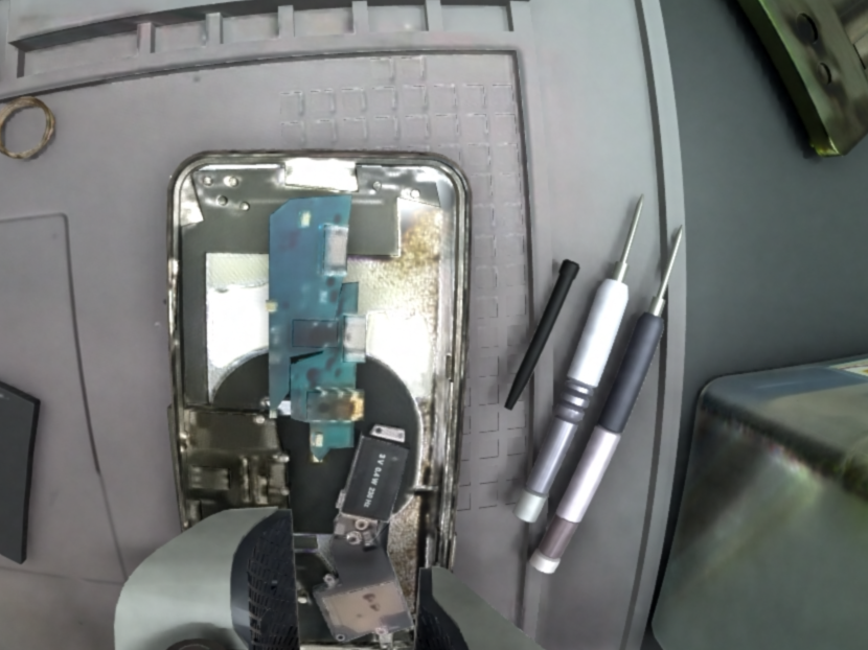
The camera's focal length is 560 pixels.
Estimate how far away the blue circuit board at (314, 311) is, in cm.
13.0
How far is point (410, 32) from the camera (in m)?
0.123
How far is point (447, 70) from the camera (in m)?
0.127
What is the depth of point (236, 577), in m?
0.068
